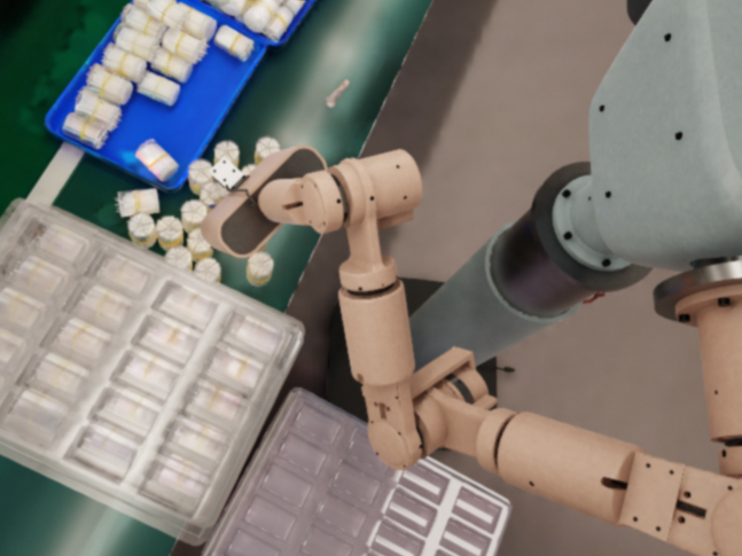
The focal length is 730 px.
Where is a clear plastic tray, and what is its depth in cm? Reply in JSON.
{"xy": [119, 405], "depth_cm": 95.3}
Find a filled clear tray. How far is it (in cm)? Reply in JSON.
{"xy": [239, 295], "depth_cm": 107.0}
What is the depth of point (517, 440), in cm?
69.4
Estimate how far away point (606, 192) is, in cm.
77.8
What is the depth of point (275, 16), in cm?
127.5
